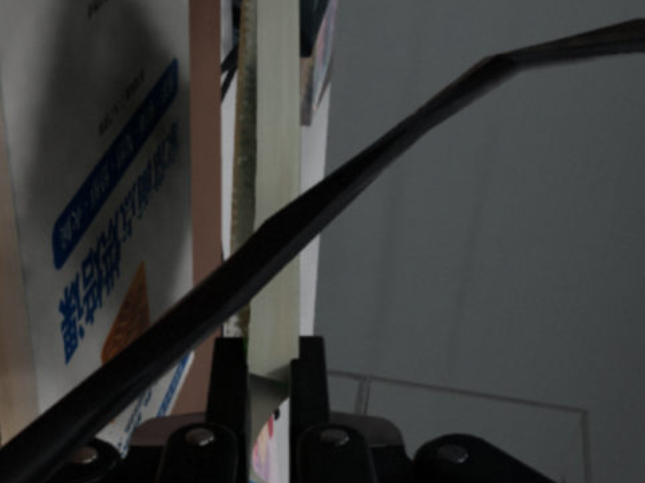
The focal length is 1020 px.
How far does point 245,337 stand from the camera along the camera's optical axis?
0.201 meters

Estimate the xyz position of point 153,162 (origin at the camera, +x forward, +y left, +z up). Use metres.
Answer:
(0.380, 0.063, 0.030)

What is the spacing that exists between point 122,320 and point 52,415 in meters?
0.287

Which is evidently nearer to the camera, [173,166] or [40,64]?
[40,64]

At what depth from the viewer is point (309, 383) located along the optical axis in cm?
18.9

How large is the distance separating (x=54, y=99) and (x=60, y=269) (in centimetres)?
5.2

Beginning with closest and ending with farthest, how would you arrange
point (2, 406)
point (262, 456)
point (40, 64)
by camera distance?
1. point (40, 64)
2. point (2, 406)
3. point (262, 456)

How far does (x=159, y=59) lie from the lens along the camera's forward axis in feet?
1.216

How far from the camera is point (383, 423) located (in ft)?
0.595

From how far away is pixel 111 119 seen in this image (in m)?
0.325

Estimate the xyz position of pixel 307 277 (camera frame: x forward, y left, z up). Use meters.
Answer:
(1.558, 0.024, -0.055)

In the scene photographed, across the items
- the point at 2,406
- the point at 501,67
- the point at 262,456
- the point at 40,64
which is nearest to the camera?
the point at 501,67

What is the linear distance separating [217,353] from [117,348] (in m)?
0.175

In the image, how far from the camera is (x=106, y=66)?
1.028 ft

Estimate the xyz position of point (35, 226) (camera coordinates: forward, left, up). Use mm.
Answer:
(273, 77, 4)

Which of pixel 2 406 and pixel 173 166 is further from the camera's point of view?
pixel 173 166

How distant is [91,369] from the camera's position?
0.339 metres

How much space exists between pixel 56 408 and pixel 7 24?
174mm

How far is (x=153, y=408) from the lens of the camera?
0.430 m

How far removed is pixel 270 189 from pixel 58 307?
0.385 ft

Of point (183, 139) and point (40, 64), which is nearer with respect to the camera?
point (40, 64)

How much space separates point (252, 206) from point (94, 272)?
0.133m

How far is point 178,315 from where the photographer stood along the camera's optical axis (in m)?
0.091
